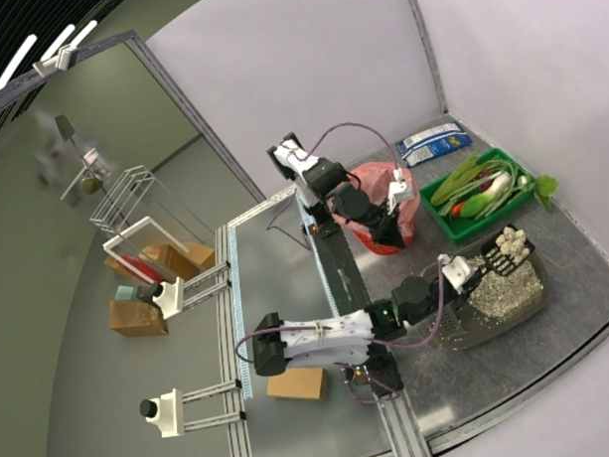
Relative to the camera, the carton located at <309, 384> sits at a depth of 0.773 m.
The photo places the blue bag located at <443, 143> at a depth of 1.093 m.
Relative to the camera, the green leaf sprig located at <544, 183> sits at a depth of 0.695 m.
